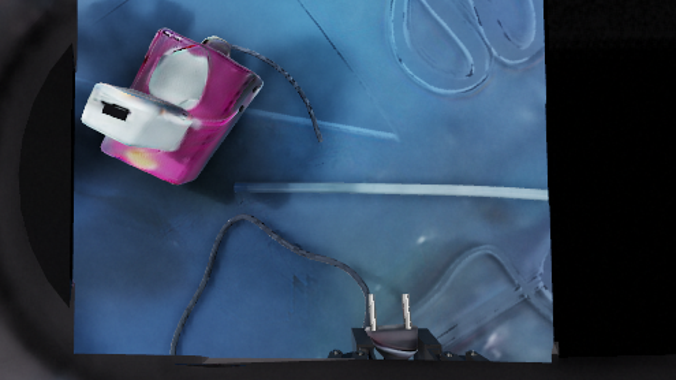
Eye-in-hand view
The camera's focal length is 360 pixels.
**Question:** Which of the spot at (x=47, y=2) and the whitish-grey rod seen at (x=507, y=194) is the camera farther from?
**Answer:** whitish-grey rod seen at (x=507, y=194)

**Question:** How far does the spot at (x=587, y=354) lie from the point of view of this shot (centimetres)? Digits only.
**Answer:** 1.8

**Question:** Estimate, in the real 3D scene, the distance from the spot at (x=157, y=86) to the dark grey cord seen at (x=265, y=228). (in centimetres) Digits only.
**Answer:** 12.3

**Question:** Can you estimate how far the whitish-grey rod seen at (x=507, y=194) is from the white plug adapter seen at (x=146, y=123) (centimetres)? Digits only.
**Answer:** 23.8

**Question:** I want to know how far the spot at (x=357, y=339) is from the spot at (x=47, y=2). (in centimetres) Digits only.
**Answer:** 19.0

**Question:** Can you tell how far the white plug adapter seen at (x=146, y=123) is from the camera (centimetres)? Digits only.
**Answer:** 17.4

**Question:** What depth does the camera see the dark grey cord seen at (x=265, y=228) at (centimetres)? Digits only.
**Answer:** 25.7

